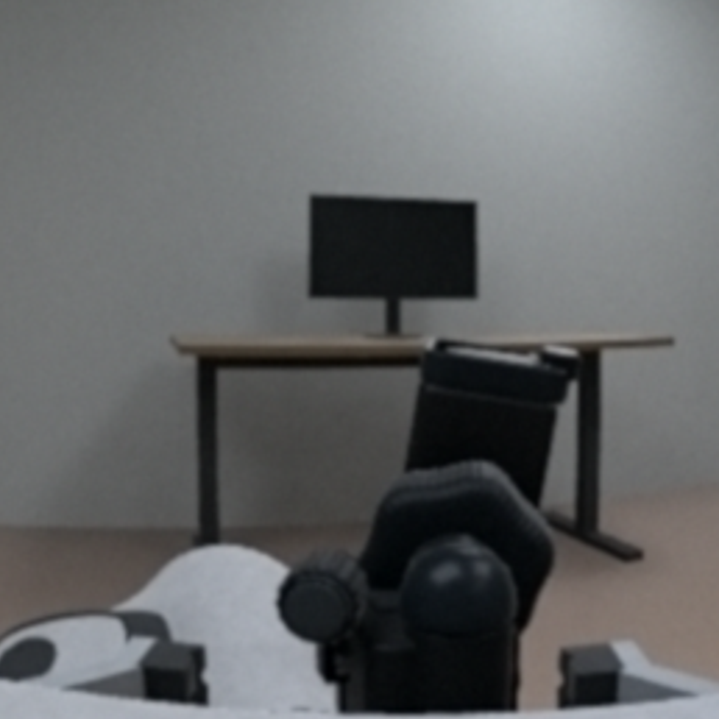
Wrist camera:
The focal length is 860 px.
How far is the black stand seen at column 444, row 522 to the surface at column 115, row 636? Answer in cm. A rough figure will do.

Around 21 cm

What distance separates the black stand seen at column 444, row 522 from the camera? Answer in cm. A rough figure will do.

Around 19 cm

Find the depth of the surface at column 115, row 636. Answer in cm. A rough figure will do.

Around 35 cm

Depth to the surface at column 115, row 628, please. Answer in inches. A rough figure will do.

Around 14 in

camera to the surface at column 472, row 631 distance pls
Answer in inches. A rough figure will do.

Around 6 in

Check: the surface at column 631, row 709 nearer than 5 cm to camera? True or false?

False

